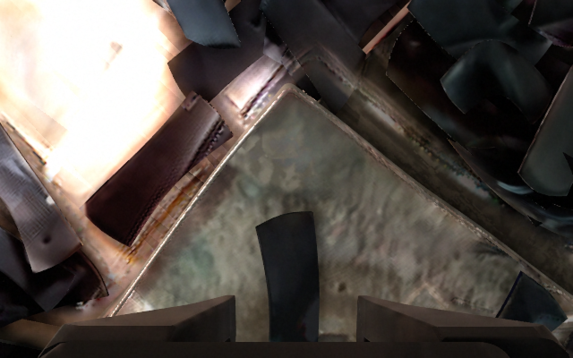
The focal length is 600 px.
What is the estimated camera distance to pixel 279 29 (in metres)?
0.19

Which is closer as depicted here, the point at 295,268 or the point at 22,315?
the point at 295,268

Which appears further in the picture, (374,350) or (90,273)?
(90,273)

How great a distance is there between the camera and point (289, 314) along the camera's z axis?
0.618 feet

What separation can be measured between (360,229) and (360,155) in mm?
23

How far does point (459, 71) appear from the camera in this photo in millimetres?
172

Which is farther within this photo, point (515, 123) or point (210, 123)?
point (210, 123)

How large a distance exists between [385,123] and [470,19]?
0.04 m

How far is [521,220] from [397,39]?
0.247ft

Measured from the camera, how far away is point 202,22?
18.5 cm

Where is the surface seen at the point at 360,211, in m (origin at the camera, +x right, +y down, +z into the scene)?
(0.023, 0.010, 0.182)

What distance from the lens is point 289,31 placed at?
188 mm

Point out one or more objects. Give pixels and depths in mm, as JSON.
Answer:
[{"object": "punched strap", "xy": [35, 206], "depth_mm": 210}, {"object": "black strap", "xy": [505, 75], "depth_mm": 175}]

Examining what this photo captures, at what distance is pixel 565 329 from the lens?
19.3 cm

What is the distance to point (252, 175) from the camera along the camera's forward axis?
179 mm

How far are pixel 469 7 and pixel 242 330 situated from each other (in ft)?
0.40

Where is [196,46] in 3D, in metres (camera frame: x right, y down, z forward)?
(-0.029, -0.043, 0.196)

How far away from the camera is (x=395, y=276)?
18.8 cm
